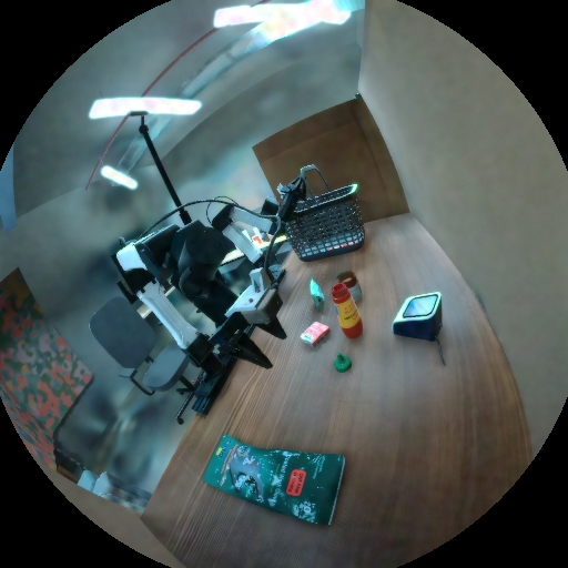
the white electronic gadget at pixel 418,322 camera range:
37.4 cm
depth reading for the pink tissue pack at pixel 317,335:
56.2 cm
lens-to-pixel 282,381 distance:
50.7 cm
estimated depth of the plastic basket at pixel 312,256:
102.7 cm
measured depth of pixel 440,456:
18.8 cm
larger camera distance pixel 232,496 or pixel 130,376:
pixel 130,376
